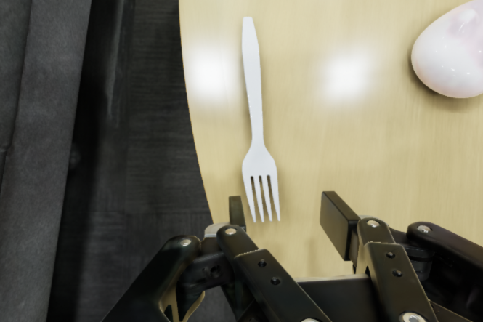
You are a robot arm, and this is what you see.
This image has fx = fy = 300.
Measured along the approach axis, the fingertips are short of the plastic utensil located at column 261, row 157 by 5 centimeters.
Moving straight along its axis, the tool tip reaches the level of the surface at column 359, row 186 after 5 centimeters.
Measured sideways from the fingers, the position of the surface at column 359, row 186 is 7 centimeters right.
